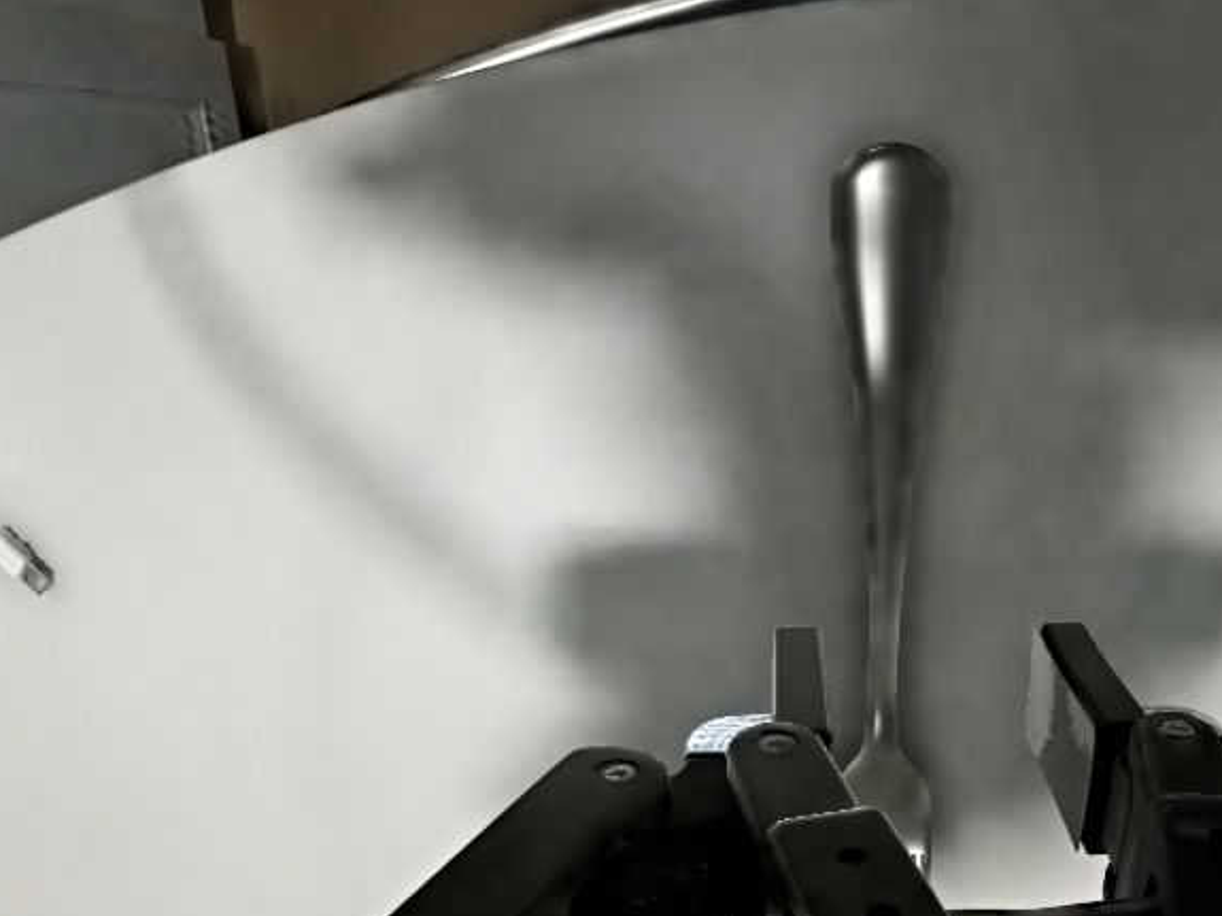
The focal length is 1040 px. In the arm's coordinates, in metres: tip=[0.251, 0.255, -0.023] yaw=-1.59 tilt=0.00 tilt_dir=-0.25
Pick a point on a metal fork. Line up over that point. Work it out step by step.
Metal fork: pixel (904, 311)
Going straight down, the gripper lands at: (894, 587)
Offset right in the image ≈ 0.001 m
Offset up in the image ≈ 0.056 m
Image right, in the arm's axes = (cos(yaw), sin(yaw)) = (cos(-1.59), sin(-1.59)) = (-0.019, -1.000)
Image up, in the arm's axes = (-sin(yaw), cos(yaw)) = (1.000, -0.019)
Move = offset right * image right + offset up * image up = 0.001 * (-0.019, -1.000) + 0.056 * (1.000, -0.019) = (0.056, -0.002) m
Target = tip + move = (0.251, 0.255) + (0.056, -0.002) = (0.307, 0.253) m
Distance to move = sqrt(0.056^2 + (-0.002)^2) = 0.056 m
Lined up before moving (within 0.02 m)? 0.056 >= 0.02, so no
